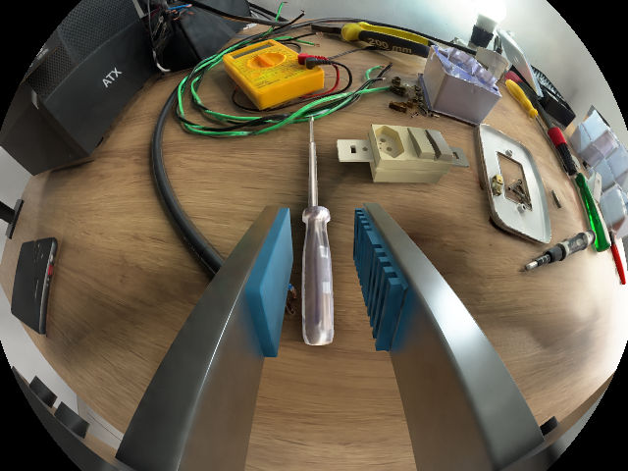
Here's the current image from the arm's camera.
Compute the displacement from the fingertips to the yellow multimeter at pixel (281,69) in the end-effector frame.
=> 4 centimetres left / 11 centimetres up / 15 centimetres forward.
Before approaching the flat black slab, how far must I move horizontally and vertically to be lined up?
=> 30 centimetres left / 3 centimetres down.
Euclidean distance, fingertips → the white wall plate at pixel (522,220)?
=> 19 centimetres.
How far apart sideways are the gripper tips and the point at (141,54), and in what direction?
=> 26 centimetres left.
